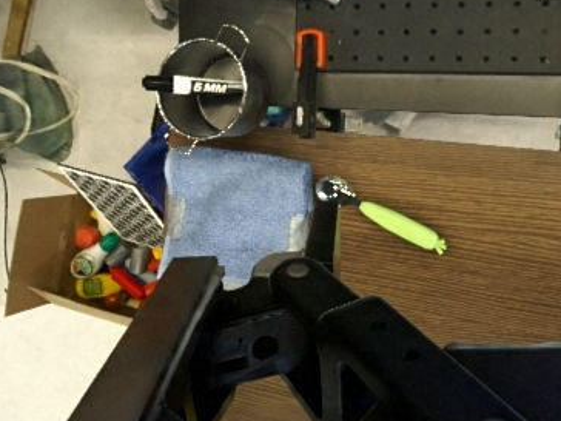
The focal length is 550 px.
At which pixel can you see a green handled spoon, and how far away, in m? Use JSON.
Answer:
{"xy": [412, 227], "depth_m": 0.553}

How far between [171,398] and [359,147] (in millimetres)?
508

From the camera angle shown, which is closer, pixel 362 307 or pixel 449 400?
pixel 449 400

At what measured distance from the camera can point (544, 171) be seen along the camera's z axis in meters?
0.511

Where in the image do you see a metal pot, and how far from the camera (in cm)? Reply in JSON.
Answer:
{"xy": [214, 54], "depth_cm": 58.3}

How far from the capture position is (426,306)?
0.575 meters

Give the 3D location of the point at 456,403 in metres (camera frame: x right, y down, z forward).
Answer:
(0.025, 0.026, 0.074)

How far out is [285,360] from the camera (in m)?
0.121

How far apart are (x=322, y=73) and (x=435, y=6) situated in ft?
0.429

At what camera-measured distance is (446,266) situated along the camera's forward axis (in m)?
0.561

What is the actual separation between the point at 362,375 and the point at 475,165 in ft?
1.614

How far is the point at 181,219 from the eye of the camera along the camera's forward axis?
64.1cm

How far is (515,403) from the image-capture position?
0.081 metres

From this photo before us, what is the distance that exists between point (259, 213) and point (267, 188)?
2.8cm

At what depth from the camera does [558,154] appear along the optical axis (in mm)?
504

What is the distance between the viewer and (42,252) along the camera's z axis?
136.9 cm

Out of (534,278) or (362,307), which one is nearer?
(362,307)

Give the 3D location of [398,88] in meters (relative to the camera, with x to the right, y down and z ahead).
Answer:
(0.119, -0.122, 0.524)
